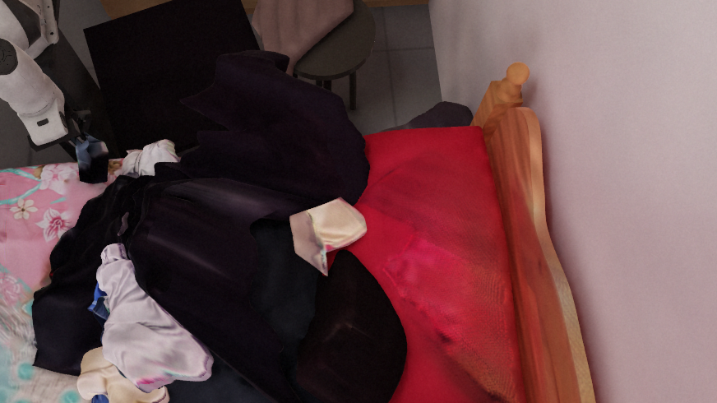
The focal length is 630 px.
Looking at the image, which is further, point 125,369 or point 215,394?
point 215,394

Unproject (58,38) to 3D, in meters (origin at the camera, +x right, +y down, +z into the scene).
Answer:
(-0.729, -0.397, 1.507)

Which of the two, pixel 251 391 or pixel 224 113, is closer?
pixel 251 391

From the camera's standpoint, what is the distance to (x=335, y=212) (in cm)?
126.2

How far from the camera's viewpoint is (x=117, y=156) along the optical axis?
199.8 centimetres

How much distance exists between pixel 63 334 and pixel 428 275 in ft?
2.47

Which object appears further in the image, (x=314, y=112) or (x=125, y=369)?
(x=314, y=112)

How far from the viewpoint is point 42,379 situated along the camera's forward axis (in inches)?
49.99

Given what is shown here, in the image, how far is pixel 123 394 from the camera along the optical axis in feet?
3.83

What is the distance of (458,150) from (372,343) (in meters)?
0.44

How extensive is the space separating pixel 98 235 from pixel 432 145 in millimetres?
723

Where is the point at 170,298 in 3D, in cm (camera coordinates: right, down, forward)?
(-31.7, 16.3, 105.1)

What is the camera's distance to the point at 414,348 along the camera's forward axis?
1194mm

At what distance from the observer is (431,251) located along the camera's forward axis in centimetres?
124.3

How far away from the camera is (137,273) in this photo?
1.09 meters

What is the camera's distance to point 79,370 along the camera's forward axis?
4.108ft

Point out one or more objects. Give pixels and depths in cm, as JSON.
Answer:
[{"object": "dark coat", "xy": [271, 127], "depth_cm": 126.6}, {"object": "black garment", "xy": [370, 352], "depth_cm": 111.4}, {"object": "cream cloth", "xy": [321, 225], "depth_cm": 125.1}, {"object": "dark jacket", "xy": [207, 274], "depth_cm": 108.0}, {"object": "red bedding", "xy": [418, 176], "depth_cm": 128.6}, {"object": "striped cloth", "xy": [283, 25], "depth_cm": 162.2}]

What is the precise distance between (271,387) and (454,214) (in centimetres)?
48.5
